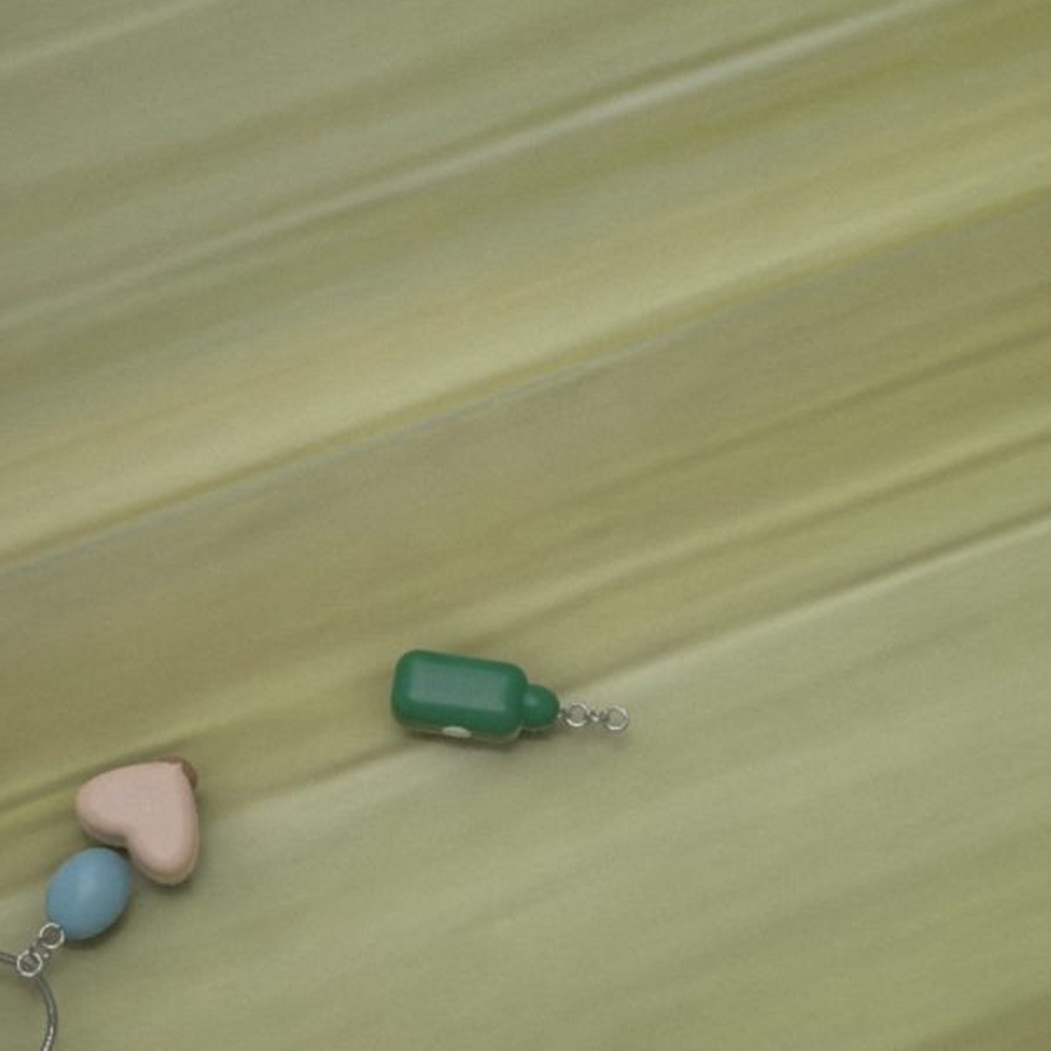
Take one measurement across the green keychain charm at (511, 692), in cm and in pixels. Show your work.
True size: about 1.3 cm
Opposite edges: (504, 741), (516, 664)
Size in pixels = sqrt((516 - 504)^2 + (741 - 664)^2) = 78 px
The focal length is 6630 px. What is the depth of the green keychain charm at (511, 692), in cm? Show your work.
Distance = focal length * true size / size in pixels = 6630 * 1.3 / 78 = 110.5 cm
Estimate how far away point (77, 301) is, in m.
1.15
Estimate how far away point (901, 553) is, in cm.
114.7
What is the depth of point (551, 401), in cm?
115.2
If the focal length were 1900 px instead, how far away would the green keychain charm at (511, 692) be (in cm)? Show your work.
Distance = focal length * true size / size in pixels = 1900 * 1.3 / 78 = 31.7 cm
